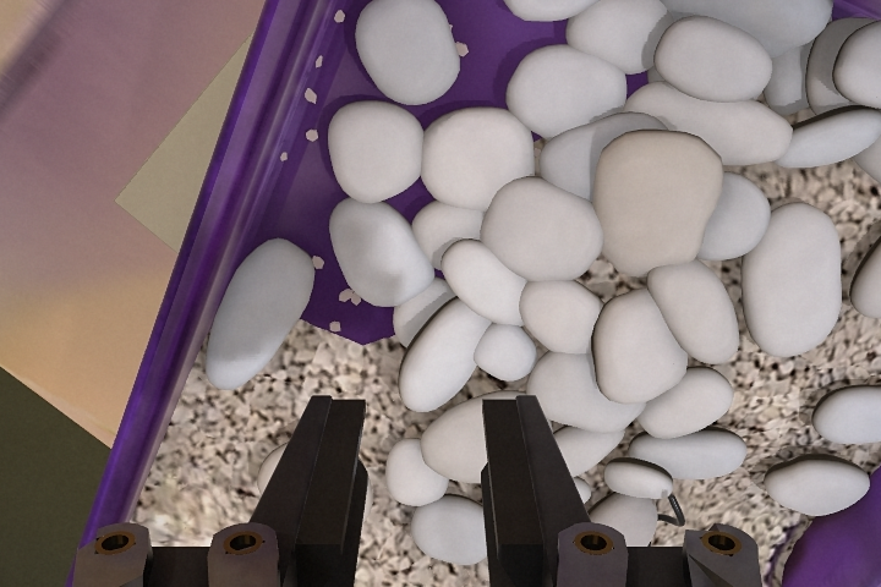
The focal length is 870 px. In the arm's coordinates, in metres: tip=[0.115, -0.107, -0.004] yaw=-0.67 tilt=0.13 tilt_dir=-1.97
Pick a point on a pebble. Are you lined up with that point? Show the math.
Pebble: at (501, 352)
Where the gripper would land: (419, 312)
Error right in the picture ≈ 0.023 m
Error up in the picture ≈ -0.008 m
Picture right, in the arm's axes = (cos(yaw), sin(yaw)) = (cos(-0.67), sin(-0.67)) = (0.784, -0.621)
Picture up, in the arm's axes = (-sin(yaw), cos(yaw)) = (0.621, 0.784)
Move = error right · picture right + error up · picture up = 0.023 · (0.784, -0.621) + (-0.008) · (0.621, 0.784) = (0.013, -0.021) m
Goal = tip + move = (0.115, -0.107) + (0.013, -0.021) = (0.128, -0.128) m
Length of the move = √(0.013² + (-0.021)²) = 0.025 m
Lined up (within 0.02 m)? 0.025 ≥ 0.02, so no
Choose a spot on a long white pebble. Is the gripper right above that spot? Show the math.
Long white pebble: at (274, 287)
Where the gripper would land: (419, 312)
Error right in the picture ≈ -0.042 m
Error up in the picture ≈ 0.009 m
Picture right, in the arm's axes = (cos(yaw), sin(yaw)) = (cos(-0.67), sin(-0.67)) = (0.784, -0.621)
Picture up, in the arm's axes = (-sin(yaw), cos(yaw)) = (0.621, 0.784)
Move = error right · picture right + error up · picture up = -0.042 · (0.784, -0.621) + 0.009 · (0.621, 0.784) = (-0.027, 0.033) m
Goal = tip + move = (0.115, -0.107) + (-0.027, 0.033) = (0.088, -0.074) m
Length of the move = √((-0.027)² + 0.033²) = 0.043 m
Lined up (within 0.02 m)? 0.043 ≥ 0.02, so no
